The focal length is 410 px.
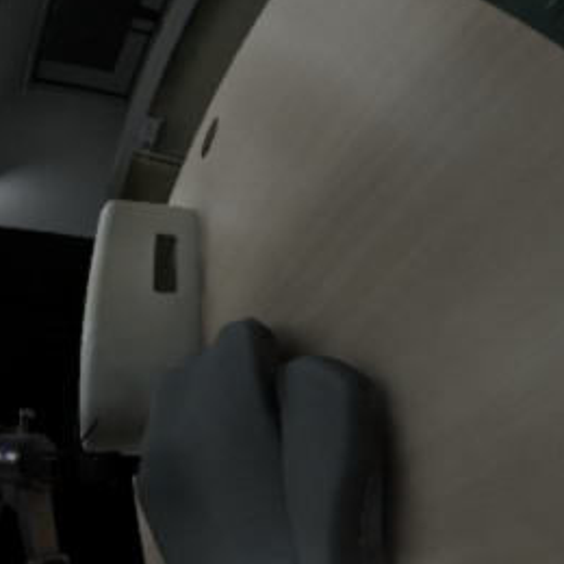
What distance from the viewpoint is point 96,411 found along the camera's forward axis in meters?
0.348

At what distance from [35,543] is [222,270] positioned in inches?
12.97

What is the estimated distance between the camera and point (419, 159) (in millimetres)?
137

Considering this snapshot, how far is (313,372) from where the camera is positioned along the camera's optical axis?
0.455 feet

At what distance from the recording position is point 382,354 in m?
0.136

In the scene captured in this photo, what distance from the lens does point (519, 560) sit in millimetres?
73

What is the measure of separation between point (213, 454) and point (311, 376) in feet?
0.255

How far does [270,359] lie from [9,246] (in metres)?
1.666

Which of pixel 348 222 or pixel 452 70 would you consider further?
pixel 348 222

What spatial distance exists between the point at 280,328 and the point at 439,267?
103 mm

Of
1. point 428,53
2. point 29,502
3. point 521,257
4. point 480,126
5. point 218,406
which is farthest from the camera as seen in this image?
point 29,502

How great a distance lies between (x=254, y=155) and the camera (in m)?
0.294

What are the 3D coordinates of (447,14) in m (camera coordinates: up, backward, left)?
(0.115, -0.138, -0.060)

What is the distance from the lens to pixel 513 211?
0.099m

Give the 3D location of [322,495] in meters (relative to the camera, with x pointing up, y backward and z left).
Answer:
(-0.066, -0.115, -0.011)

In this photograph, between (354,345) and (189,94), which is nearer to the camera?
(354,345)

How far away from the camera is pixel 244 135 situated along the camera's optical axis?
0.331m
